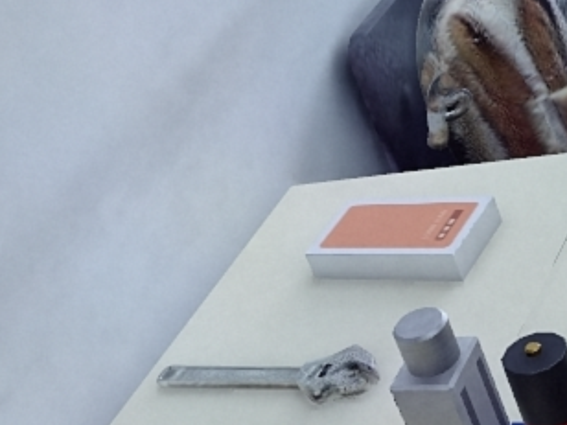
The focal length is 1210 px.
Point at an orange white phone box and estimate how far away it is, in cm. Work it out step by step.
Location: (453, 227)
Opposite edges: (313, 243), (491, 237)
Size in the image = √((491 − 313)² + (243 − 237)²) = 178 px
Actual size ≈ 18.8 cm
Distance = focal length × actual size / size in the image = 1210 × 18.8 / 178 = 127.8 cm
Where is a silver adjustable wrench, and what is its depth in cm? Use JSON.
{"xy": [326, 387], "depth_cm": 107.2}
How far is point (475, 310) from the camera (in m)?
1.105
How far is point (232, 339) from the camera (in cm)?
122.8
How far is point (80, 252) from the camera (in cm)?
117.5
